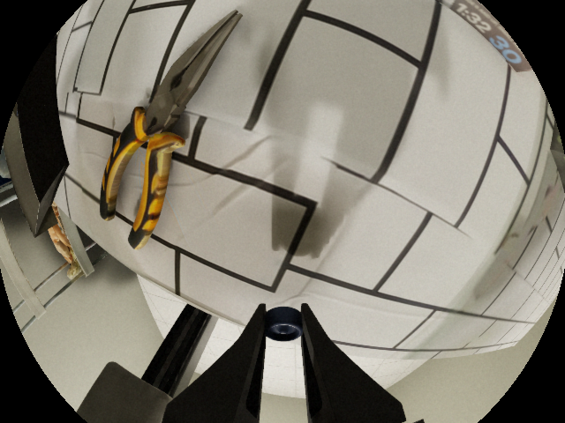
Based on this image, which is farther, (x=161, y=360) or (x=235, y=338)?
(x=235, y=338)

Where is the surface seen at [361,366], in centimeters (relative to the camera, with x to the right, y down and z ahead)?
(71.5, 140.1, 131.1)

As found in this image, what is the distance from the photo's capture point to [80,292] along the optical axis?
643mm

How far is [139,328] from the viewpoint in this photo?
1198mm

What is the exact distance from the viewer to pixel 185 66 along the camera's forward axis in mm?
70

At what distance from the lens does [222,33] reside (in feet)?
0.21

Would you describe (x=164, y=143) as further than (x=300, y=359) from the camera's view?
No

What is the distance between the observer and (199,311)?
1.842 ft

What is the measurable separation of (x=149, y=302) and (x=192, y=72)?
6.189 feet

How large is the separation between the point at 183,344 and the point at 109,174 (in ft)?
1.84

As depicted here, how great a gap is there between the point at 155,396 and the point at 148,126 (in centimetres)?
45.1

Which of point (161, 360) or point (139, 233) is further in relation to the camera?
point (161, 360)

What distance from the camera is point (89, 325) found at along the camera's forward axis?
665 mm

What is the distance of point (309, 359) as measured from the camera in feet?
0.26

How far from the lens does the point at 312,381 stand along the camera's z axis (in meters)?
0.07

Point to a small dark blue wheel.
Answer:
(283,330)

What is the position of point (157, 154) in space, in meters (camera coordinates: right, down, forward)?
(-0.065, -0.030, 0.087)

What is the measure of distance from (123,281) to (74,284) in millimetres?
449
